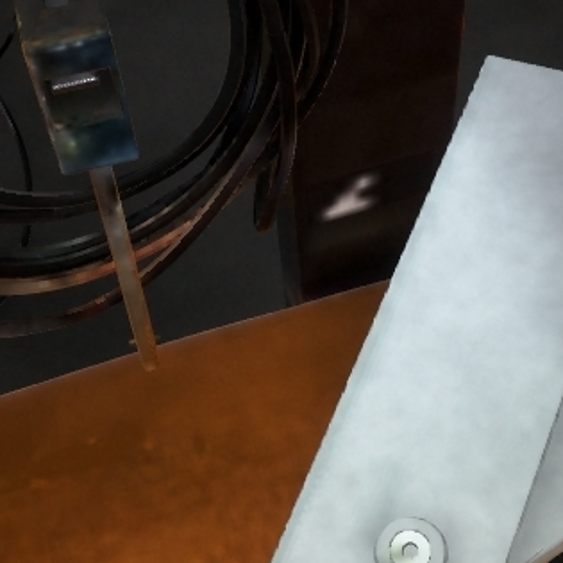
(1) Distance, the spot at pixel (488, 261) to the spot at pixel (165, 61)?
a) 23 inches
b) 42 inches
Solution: b
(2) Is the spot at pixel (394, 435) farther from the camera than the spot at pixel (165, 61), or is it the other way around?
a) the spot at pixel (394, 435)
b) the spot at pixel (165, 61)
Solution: b
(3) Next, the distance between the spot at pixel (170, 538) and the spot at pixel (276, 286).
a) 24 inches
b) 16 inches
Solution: a
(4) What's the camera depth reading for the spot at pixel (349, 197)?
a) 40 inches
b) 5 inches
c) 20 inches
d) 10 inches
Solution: c
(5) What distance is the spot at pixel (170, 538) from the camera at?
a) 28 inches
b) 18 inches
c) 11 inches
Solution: b
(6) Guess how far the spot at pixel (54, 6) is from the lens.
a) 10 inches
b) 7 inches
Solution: a
